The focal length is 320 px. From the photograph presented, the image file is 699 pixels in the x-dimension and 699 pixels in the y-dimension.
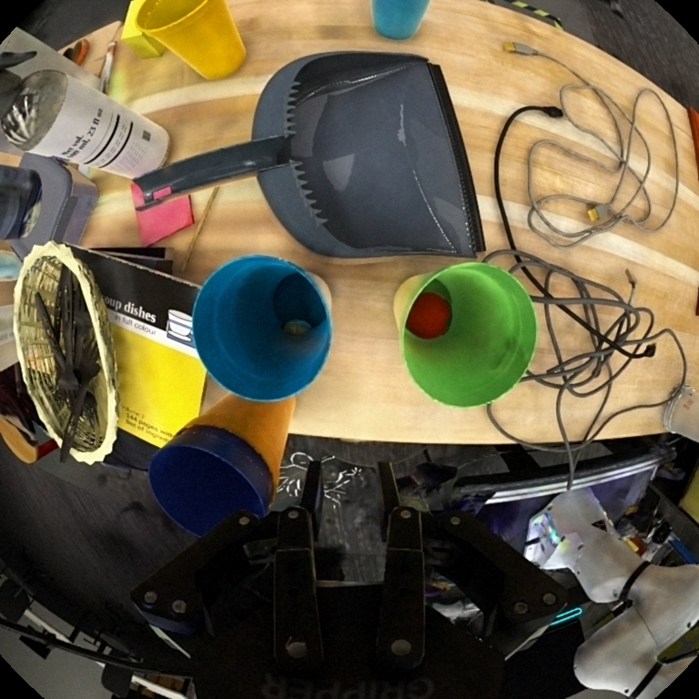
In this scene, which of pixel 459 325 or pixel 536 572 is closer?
pixel 536 572

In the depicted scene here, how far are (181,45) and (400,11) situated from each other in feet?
0.70

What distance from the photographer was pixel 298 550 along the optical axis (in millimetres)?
87

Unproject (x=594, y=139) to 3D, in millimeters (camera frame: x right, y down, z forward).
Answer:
(310, -265, 256)

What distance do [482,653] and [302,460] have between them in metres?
1.53

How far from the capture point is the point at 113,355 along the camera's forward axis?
23.7 centimetres

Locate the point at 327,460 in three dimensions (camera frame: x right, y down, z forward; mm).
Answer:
(-108, 535, 1483)

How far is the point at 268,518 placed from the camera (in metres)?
0.11

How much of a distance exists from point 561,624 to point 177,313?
1.17 metres

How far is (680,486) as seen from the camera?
0.87 m

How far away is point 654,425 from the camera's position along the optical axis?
1.170ft

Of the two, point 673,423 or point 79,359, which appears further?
point 673,423

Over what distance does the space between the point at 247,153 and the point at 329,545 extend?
195.2 centimetres

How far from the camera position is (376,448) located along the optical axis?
0.58 meters

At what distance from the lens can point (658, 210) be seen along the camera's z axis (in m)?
0.27

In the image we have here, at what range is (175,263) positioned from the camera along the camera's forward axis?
31.5 cm

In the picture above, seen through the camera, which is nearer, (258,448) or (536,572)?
(536,572)
